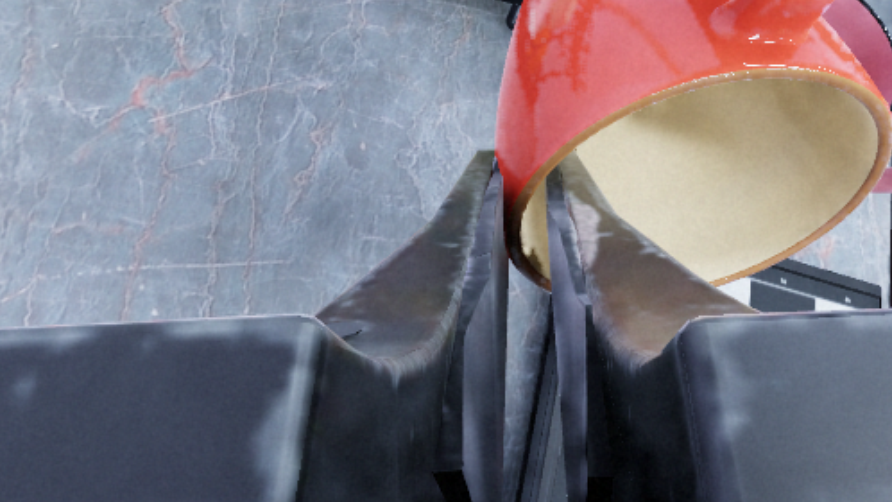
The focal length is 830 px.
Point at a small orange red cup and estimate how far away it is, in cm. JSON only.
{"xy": [677, 124], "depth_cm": 17.4}
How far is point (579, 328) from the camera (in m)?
0.086
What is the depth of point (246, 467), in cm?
3.2
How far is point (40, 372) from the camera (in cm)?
3.4
